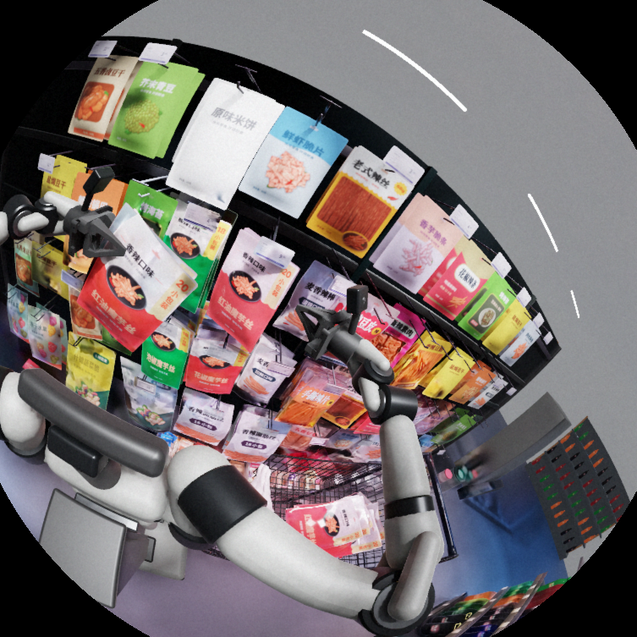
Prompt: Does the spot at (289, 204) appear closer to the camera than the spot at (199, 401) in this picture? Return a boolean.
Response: true

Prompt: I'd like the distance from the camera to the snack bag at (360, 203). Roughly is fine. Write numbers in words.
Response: fifty-two centimetres

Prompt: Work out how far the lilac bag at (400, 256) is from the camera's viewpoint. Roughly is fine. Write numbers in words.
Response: sixty centimetres

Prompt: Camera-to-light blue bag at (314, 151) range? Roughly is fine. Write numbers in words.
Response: forty-eight centimetres

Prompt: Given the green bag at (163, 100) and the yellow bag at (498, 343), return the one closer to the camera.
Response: the green bag

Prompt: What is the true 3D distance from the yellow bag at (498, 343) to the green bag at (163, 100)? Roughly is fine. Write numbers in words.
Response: one hundred thirty-four centimetres

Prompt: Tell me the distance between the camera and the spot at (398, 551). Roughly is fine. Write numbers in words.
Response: eighteen centimetres

